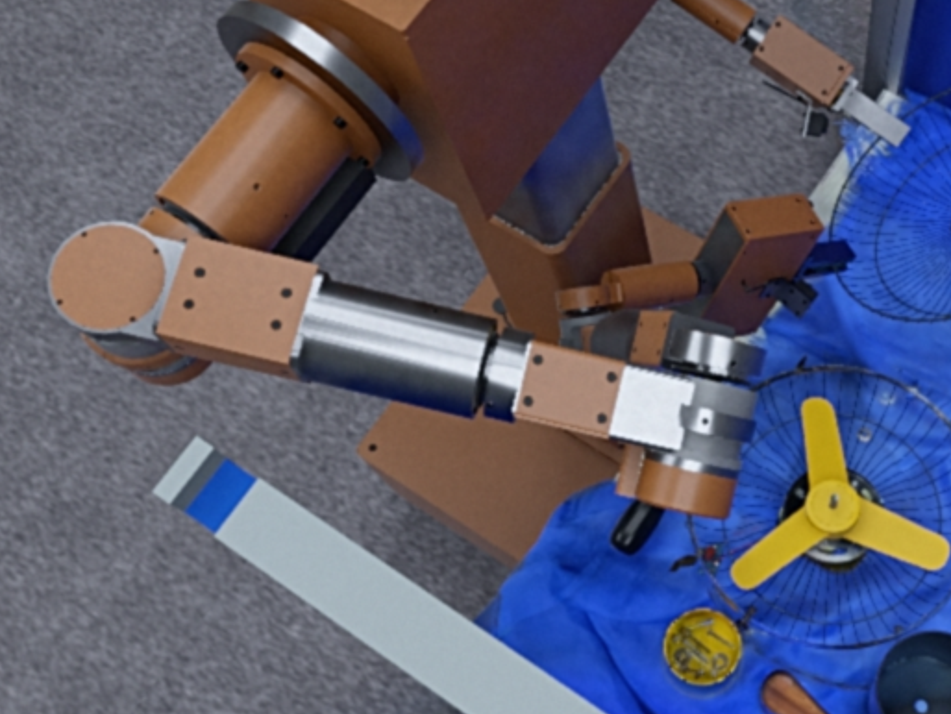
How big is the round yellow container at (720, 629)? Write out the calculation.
Actual size: about 7.5 cm
Edge pixels: (664, 646), (739, 646)
Apparent size = 739 - 664 = 75 px
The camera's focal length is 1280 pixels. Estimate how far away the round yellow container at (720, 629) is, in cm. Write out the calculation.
Distance from the camera = focal length * actual size / apparent size = 1280 * 7.5 / 75 = 128.0 cm
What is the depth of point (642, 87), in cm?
238.2
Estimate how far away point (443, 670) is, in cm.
71.2
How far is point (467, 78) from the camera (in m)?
0.911
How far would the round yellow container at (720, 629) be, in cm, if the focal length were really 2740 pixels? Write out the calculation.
Distance from the camera = focal length * actual size / apparent size = 2740 * 7.5 / 75 = 274.0 cm
